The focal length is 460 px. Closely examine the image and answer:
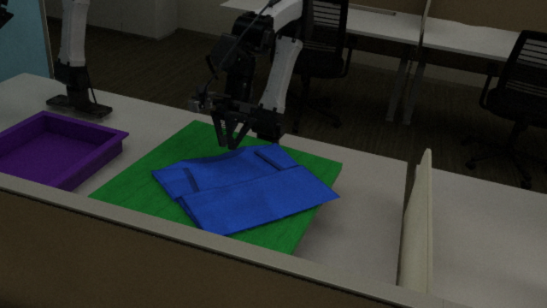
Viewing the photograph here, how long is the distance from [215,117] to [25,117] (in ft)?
2.404

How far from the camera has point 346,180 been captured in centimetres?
128.3

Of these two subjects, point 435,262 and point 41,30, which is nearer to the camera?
point 435,262

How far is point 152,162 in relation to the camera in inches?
42.09

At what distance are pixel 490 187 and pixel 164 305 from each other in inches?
40.11

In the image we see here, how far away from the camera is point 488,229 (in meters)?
1.157

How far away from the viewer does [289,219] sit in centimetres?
94.2

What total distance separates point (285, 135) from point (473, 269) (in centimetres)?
68.0

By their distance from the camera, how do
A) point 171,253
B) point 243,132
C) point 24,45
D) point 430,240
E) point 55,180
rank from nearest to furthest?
point 171,253 → point 430,240 → point 243,132 → point 55,180 → point 24,45

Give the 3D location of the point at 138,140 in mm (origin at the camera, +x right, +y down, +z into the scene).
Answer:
(-394, -38, 1349)

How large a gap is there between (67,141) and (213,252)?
2.807 ft

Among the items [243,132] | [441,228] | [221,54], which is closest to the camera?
[221,54]

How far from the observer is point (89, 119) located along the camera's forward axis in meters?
1.429

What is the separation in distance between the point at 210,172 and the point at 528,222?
0.828 meters

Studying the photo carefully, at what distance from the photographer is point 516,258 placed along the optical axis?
1072 millimetres

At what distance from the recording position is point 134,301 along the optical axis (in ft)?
2.341

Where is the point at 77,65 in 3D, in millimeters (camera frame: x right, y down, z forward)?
(-572, -258, 1352)

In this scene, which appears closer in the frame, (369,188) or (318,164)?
(318,164)

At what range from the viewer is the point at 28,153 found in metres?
1.222

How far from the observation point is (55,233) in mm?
692

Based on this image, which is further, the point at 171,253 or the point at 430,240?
the point at 430,240

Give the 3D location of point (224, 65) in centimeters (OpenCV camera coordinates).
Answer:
(-9.6, -17.3, 90.7)

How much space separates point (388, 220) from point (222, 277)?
62.1 centimetres
